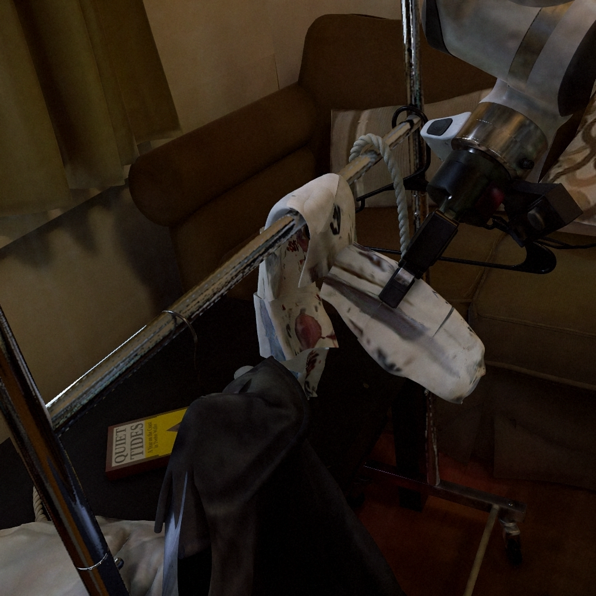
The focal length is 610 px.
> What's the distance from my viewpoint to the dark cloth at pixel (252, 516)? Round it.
0.48 metres
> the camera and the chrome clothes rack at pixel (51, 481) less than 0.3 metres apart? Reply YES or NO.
NO
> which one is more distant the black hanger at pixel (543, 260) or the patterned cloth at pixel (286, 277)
the black hanger
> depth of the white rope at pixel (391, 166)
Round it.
0.76 metres
